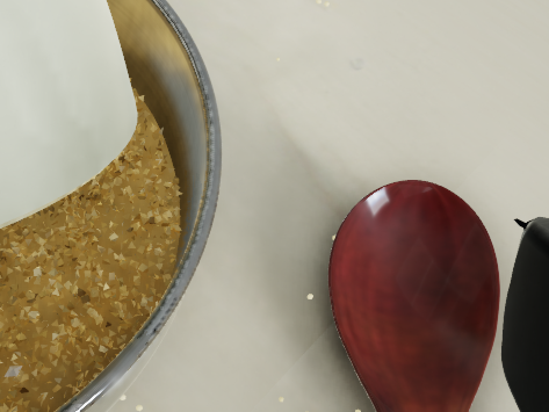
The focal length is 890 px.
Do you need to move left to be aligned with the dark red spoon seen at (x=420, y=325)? nope
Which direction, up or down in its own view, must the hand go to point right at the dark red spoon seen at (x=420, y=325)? down
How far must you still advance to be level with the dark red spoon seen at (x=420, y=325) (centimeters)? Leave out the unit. 6.9
